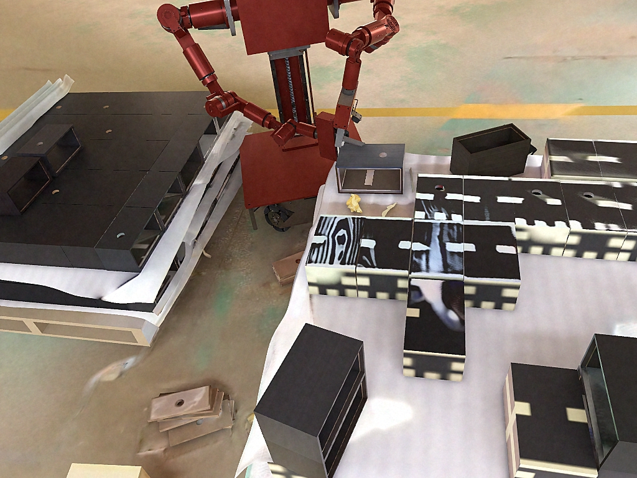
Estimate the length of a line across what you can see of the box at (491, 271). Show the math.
Actual size: about 24.2 cm
Opposite edges: (491, 308), (492, 221)
Size in pixels = sqrt((492 - 491)^2 + (308 - 221)^2) = 87 px
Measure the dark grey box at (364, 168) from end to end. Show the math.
Actual size: about 22.4 cm
Opposite edges: (335, 168), (404, 168)
Size in pixels = 404 - 335 = 69 px
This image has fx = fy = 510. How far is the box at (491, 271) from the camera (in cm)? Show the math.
Depth = focal length * actual size / size in pixels = 510 * 24.2 / 87 = 141.9 cm
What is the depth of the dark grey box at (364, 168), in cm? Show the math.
Depth = focal length * actual size / size in pixels = 510 * 22.4 / 69 = 165.6 cm
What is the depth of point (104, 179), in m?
2.011
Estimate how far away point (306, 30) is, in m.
1.805
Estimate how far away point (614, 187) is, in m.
1.470
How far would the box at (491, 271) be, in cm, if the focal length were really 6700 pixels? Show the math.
Depth = focal length * actual size / size in pixels = 6700 * 24.2 / 87 = 1863.7 cm
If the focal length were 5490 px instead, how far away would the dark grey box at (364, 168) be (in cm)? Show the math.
Depth = focal length * actual size / size in pixels = 5490 * 22.4 / 69 = 1782.3 cm
